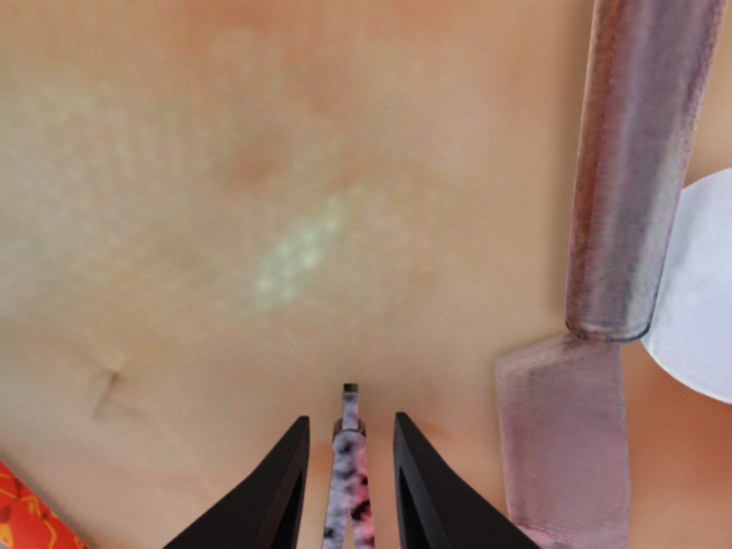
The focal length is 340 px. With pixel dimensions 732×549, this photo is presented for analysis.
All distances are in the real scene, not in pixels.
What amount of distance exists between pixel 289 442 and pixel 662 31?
117 millimetres

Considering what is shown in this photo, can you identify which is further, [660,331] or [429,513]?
[660,331]

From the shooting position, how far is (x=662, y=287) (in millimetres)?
84

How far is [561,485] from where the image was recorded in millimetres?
119

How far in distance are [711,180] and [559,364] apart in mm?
58

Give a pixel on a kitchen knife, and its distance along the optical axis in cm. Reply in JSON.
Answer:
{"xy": [575, 430], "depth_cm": 11.0}

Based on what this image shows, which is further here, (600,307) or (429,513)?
(600,307)

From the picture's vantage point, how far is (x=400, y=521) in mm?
90

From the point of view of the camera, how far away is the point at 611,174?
7.2cm

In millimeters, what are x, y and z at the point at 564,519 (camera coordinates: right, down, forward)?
(74, 92, 126)

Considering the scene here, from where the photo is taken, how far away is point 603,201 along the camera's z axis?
0.246 ft

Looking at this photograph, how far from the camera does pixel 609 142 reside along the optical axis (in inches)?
2.78

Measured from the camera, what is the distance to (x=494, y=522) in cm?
5.6

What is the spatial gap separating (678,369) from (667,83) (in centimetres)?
6.3

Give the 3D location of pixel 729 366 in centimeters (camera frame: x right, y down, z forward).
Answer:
(7.4, 1.9, 6.9)

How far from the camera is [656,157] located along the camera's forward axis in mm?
68

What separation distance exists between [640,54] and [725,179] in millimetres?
34

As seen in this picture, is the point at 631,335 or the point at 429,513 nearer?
the point at 429,513
